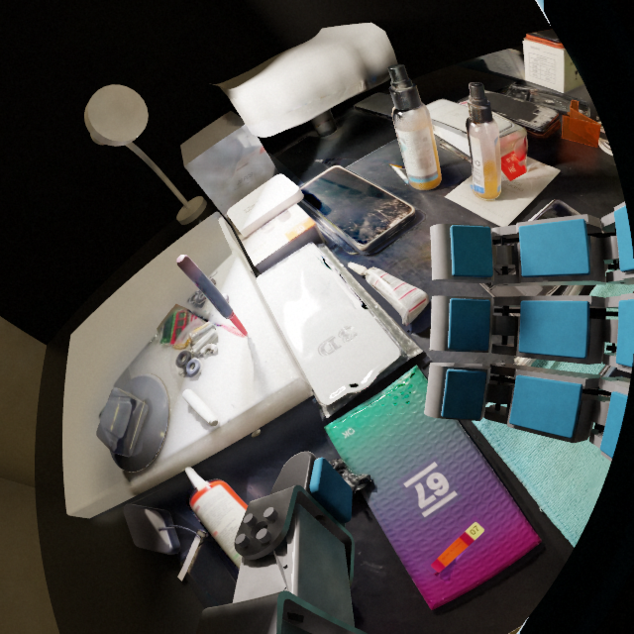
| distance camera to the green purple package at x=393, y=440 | 0.208 m |
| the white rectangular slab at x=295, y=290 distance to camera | 0.305 m |
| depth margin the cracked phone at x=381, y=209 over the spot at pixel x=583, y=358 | 0.239 m |
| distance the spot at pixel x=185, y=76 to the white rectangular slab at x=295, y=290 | 0.429 m |
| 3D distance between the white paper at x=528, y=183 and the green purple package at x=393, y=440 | 0.313 m |
